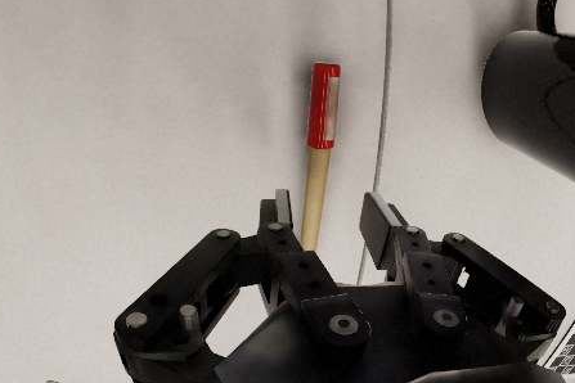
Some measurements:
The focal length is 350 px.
Should the hand be moved left or right to match up with point (x=552, y=16)? right
From the fingertips, how far forward (along the gripper axis) is point (x=197, y=216) in m? approximately 0.045 meters
If the hand keeps moving straight where it points, how far until the fingertips are level with point (x=552, y=16) in m? approximately 0.023 meters
In the gripper frame, what is the left/right and up/down move toward point (x=197, y=216) in m? left: 0.074 meters, down: 0.031 meters
